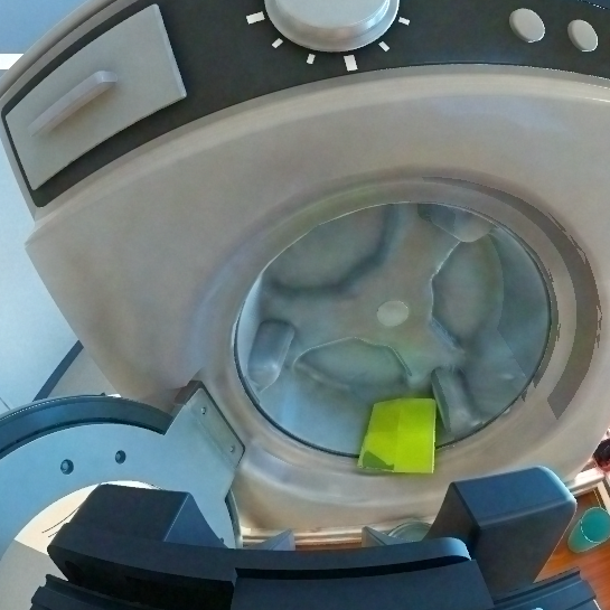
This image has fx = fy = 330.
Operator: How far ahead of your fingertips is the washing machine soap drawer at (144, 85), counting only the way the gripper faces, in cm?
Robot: About 2.0cm along the axis.
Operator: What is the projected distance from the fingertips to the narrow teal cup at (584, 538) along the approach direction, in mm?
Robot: Around 35mm to go.
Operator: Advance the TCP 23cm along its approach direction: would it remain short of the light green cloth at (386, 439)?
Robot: no
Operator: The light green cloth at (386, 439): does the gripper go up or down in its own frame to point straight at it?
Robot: Move down.
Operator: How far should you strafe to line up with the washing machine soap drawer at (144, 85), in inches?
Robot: Something like 3.0in left.
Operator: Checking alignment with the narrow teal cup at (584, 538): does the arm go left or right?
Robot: Right, judging by the image.
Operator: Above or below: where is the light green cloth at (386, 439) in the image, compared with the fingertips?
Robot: The light green cloth at (386, 439) appears above the fingertips in the image.
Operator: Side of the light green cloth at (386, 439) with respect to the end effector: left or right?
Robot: For the light green cloth at (386, 439), it's right.
